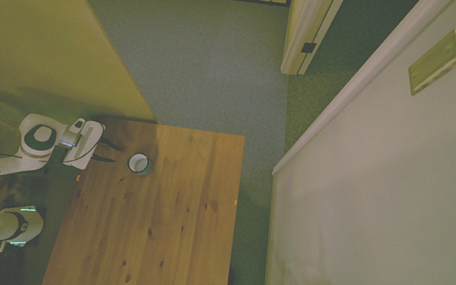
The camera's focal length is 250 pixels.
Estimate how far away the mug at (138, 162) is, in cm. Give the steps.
True size ~ 10.7 cm
Opposite edges: (133, 154), (146, 174)
Apparent size = sqrt((146 - 133)**2 + (174 - 154)**2) = 24 px
Distance from the camera = focal length * true size / apparent size = 250 * 10.7 / 24 = 111.5 cm
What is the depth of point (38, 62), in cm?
87.7
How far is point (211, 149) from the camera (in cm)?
120.7
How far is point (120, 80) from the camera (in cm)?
94.7
